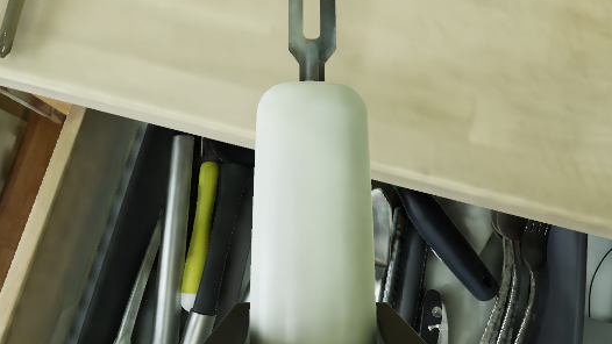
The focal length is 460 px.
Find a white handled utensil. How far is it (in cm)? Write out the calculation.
Location: (322, 169)
Opposite edges: (254, 169), (370, 169)
Apparent size = 370 - 254 = 116 px
True size ~ 2.7 cm
Depth = focal length * true size / apparent size = 460 * 2.7 / 116 = 10.7 cm
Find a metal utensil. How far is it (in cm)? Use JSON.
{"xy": [173, 203], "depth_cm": 34.6}
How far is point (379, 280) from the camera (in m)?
0.35
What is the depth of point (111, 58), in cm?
20.9
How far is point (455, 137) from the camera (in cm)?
20.4
